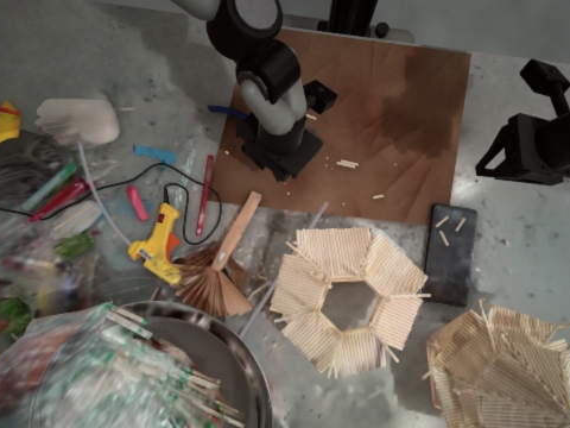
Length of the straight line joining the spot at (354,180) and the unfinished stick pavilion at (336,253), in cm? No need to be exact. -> 18
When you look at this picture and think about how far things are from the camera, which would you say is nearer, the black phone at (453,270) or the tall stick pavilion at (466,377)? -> tall stick pavilion
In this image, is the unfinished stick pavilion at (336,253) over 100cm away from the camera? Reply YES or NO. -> NO.
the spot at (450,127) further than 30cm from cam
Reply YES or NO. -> YES.
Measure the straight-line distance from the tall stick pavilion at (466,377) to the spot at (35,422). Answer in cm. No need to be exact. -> 60
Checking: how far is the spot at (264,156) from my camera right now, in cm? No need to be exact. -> 56
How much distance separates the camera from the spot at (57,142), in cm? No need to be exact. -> 76
